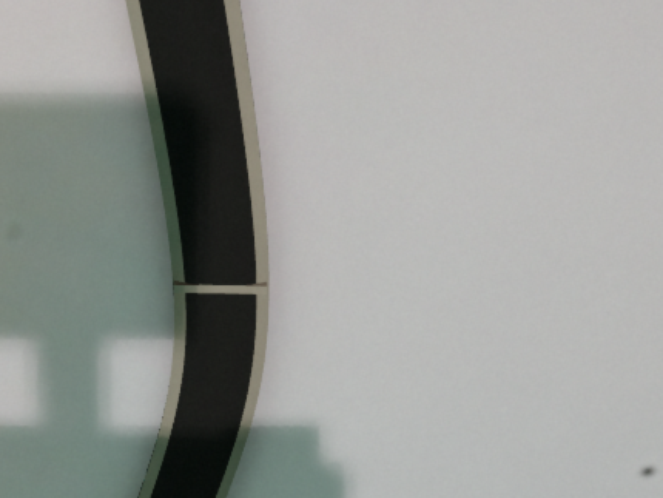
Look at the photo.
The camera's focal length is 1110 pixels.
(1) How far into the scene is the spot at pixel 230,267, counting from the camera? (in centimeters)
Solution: 22 centimeters
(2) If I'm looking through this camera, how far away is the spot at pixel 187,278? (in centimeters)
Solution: 22 centimeters
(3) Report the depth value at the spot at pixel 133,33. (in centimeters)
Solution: 19 centimeters
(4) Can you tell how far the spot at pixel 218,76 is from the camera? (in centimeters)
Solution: 19 centimeters
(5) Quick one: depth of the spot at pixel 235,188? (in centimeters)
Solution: 21 centimeters
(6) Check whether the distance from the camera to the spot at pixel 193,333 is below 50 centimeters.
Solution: yes
